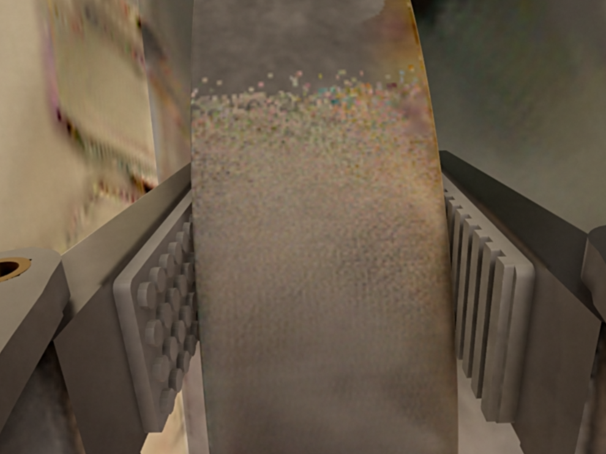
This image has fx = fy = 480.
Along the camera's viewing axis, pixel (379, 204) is seven centimetres out.
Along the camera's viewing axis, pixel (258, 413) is seven centimetres out.
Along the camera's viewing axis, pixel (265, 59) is eight centimetres out.
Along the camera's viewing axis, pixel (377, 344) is seven centimetres out.
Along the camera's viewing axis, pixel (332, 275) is seven centimetres out.
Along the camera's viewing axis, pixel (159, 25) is fifteen centimetres out.
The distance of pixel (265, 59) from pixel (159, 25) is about eight centimetres.
